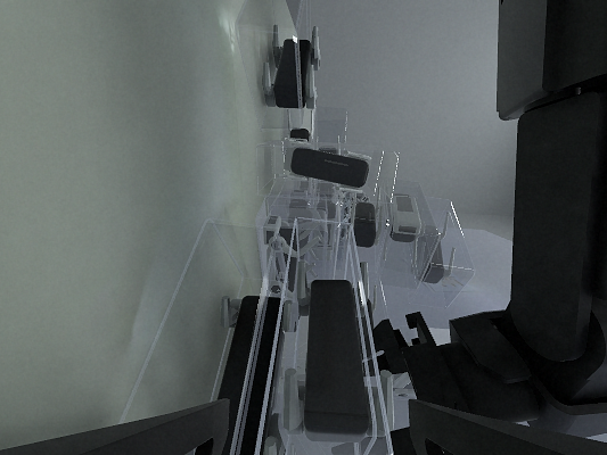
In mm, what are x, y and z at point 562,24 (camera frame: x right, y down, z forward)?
(118, -92, 98)

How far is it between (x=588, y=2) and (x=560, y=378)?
198 millimetres

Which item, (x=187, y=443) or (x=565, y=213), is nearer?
(x=187, y=443)

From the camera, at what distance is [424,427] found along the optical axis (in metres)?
0.081

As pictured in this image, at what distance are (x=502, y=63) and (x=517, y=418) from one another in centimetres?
24.6

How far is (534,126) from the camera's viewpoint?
0.411 feet

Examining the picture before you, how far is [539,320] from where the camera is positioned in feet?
0.449

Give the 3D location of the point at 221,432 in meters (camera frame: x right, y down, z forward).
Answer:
(-0.031, 0.079, 0.092)

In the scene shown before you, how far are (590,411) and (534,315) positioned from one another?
0.057 meters

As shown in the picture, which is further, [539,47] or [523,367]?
[523,367]

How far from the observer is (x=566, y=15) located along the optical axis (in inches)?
3.79

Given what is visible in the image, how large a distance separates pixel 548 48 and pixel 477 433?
0.160 m

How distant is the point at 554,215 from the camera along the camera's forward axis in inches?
4.72

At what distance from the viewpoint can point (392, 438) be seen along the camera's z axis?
0.499 ft

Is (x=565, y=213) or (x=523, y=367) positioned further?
(x=523, y=367)

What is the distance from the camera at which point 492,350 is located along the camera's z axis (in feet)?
0.521

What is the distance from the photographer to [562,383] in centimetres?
13.5
